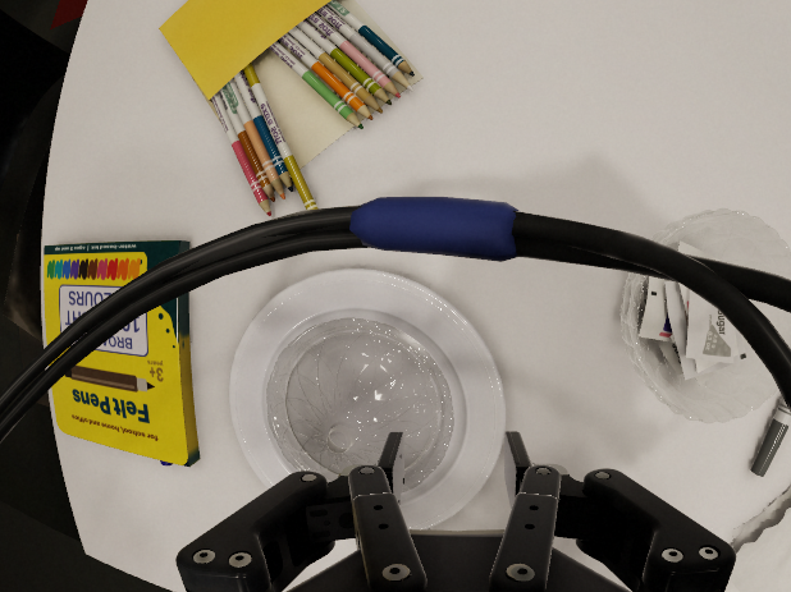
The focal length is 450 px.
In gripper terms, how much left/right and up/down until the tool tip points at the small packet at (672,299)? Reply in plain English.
5.1 inches right and 2.4 inches up should do it.

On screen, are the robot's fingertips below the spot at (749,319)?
Yes.

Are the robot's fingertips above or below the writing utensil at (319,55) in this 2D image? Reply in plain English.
In the 2D image, the robot's fingertips are below the writing utensil at (319,55).

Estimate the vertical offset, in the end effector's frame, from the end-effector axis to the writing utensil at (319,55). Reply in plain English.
For the arm to point straight at the writing utensil at (319,55), its up/down shift in the end effector's frame is 8.6 inches up.

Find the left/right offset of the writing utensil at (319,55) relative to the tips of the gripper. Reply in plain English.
3.4 inches left, more or less.

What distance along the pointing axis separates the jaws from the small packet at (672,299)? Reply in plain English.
Looks like 2.8 inches.

